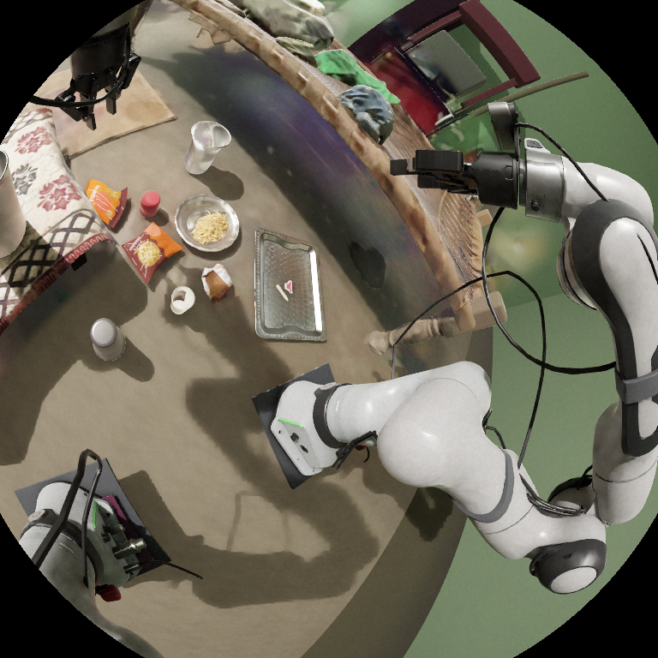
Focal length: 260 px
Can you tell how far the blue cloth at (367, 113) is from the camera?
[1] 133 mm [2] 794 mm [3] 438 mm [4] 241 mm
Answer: [3]
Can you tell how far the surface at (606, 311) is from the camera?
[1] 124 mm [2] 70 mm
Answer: [1]
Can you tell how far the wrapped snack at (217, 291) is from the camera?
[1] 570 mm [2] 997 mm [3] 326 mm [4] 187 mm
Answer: [1]
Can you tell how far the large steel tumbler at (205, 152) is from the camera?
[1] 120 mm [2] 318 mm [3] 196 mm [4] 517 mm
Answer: [4]
